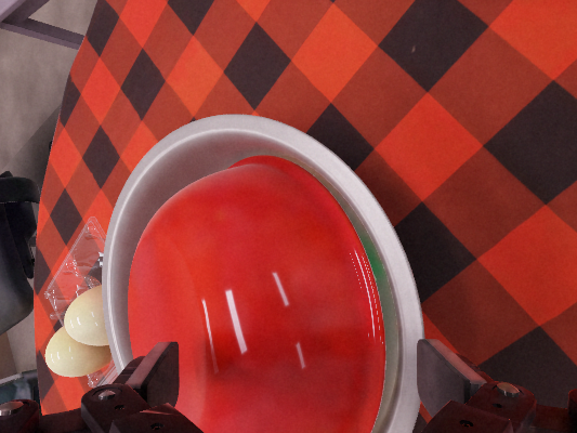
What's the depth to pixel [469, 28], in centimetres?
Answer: roughly 21 cm
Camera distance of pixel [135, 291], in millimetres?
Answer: roughly 216 mm
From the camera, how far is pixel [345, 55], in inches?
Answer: roughly 10 in
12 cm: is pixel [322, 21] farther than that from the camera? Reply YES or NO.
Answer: YES
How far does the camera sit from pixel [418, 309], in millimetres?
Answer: roughly 161 mm
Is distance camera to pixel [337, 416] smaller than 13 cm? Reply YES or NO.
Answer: NO
